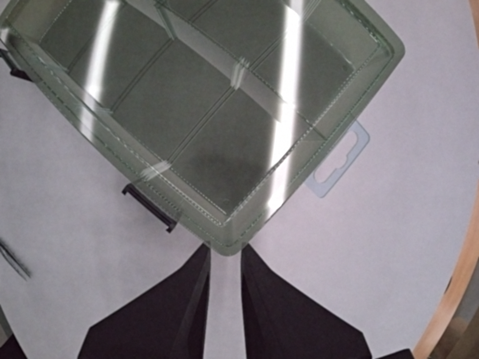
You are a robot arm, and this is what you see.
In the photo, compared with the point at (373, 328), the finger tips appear higher.
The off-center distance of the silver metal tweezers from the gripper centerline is 0.197 meters to the left.
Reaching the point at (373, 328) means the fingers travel 0.134 meters to the right, 0.121 meters down and 0.006 meters forward.
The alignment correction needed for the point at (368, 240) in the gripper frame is 0.102 meters to the right and 0.025 meters down.
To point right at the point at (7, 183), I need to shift 0.180 meters to the left and 0.022 meters up.
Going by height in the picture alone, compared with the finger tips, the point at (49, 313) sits lower.
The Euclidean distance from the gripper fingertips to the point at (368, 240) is 0.109 meters.
